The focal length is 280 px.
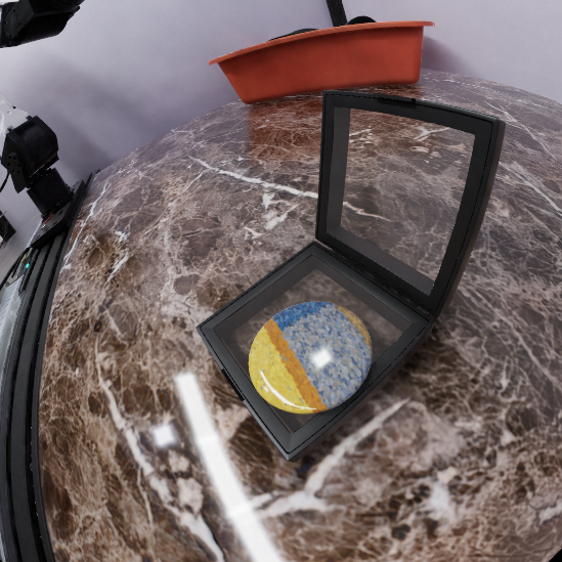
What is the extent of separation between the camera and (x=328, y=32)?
0.888 feet

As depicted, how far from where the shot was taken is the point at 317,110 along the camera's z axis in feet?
1.025

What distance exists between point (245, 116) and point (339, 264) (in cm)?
37.5

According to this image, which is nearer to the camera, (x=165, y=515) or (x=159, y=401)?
(x=165, y=515)

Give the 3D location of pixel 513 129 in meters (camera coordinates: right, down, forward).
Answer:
(0.236, -0.146, 0.181)

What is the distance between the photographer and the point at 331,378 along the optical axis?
83 millimetres

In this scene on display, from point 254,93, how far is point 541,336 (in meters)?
0.503

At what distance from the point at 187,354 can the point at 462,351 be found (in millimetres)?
116

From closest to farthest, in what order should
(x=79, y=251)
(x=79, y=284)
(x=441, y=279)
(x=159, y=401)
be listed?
(x=441, y=279)
(x=159, y=401)
(x=79, y=284)
(x=79, y=251)

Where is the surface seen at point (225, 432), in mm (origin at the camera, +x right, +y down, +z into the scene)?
(-20, 57, 93)

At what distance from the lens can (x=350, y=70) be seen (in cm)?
32.9

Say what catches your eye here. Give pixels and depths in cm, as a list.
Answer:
- round badge (311, 376): 8.5 cm
- black brooch case (375, 160): 8.8 cm
- orange plastic bin (315, 52): 31.6 cm

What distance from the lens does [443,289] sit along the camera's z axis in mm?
83

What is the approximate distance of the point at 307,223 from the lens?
16.0cm

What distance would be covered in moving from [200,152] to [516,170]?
0.337 metres

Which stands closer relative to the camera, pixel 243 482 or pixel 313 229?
pixel 243 482

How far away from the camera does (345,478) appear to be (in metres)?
0.073

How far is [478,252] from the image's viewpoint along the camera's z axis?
113mm
